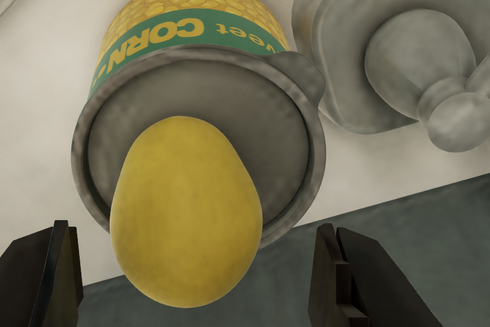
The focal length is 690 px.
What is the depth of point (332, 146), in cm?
24.0
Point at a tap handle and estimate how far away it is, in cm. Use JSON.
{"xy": [440, 91], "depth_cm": 16.8}
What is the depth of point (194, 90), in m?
0.169
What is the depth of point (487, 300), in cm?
20.5
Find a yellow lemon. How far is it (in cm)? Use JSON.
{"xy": [196, 216], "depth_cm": 14.2}
